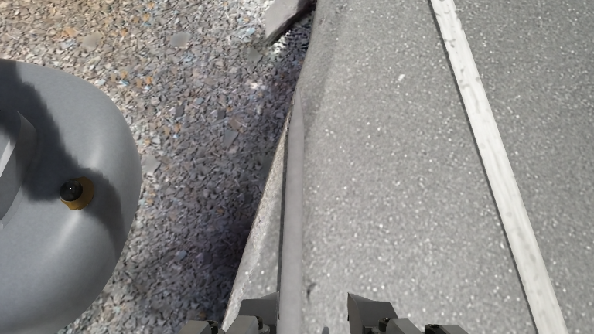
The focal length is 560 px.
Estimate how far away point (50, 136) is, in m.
1.064
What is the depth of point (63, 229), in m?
0.992
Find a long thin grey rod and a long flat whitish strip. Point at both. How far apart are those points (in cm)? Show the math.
Long thin grey rod: at (289, 318), depth ~ 24.4 cm
Long flat whitish strip: at (547, 318), depth ~ 25.2 cm
Difference in the image plane ~ 11.6 cm
Depth difference = 25.2 - 24.4 = 0.8 cm
Straight-line distance = sqrt(difference in the image plane**2 + depth difference**2) = sqrt(11.6**2 + 0.8**2) = 11.6 cm
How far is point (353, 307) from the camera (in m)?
0.200
